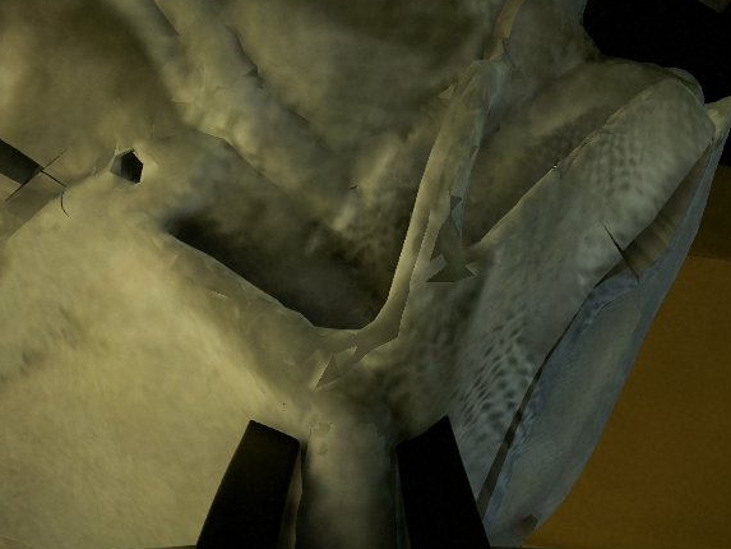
The z-distance from the camera to the spot at (174, 231) is 10 centimetres.
The range from the camera to the spot at (33, 303) is 11 centimetres.
The camera depth at the spot at (655, 442) is 33 centimetres.
